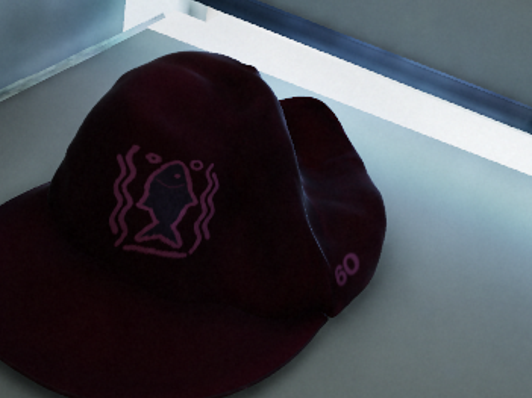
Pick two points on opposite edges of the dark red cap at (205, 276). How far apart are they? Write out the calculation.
True size ≈ 17.3 cm
Endpoints: (71, 144), (290, 360)
Size in pixels = √((290 − 71)² + (360 − 144)²) = 308 px
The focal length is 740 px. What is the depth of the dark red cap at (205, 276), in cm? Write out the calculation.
Depth = focal length × true size / size in pixels = 740 × 17.3 / 308 = 41.6 cm
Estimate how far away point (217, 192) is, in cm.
40.8
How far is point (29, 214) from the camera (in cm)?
41.3
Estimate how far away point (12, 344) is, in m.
0.344
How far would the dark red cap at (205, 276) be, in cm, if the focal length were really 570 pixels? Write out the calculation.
Depth = focal length × true size / size in pixels = 570 × 17.3 / 308 = 32.0 cm
